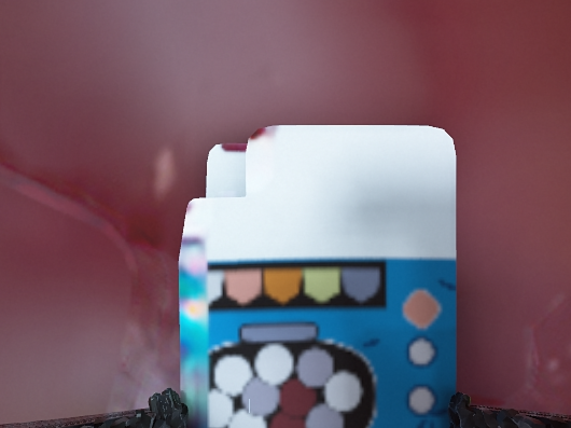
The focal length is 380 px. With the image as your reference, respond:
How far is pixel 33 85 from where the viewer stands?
0.407ft

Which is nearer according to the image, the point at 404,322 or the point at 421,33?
the point at 404,322

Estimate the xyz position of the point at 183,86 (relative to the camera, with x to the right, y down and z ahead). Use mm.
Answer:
(-32, -40, 123)

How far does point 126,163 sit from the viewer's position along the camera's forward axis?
122 millimetres

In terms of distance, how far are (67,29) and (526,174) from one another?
15.3 centimetres

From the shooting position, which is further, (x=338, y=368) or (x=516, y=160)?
(x=516, y=160)

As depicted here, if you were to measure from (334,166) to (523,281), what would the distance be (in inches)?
3.21

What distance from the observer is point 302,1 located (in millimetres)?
122

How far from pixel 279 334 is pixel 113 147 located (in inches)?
3.25

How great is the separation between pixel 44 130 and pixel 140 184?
0.114 ft

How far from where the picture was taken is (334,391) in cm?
8.0

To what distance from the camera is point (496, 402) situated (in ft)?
0.384

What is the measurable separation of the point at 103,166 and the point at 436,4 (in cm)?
11.8

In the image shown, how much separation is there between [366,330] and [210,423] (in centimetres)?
3.9

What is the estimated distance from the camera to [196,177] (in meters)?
0.122

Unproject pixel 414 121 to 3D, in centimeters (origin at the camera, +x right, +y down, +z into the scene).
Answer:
(4.1, -3.0, 12.0)

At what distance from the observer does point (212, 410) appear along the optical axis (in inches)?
3.17

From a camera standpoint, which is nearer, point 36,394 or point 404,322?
point 404,322

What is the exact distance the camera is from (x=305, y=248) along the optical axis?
81 millimetres

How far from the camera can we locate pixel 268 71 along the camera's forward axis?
122 mm

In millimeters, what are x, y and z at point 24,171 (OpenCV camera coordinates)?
(-83, -13, 123)
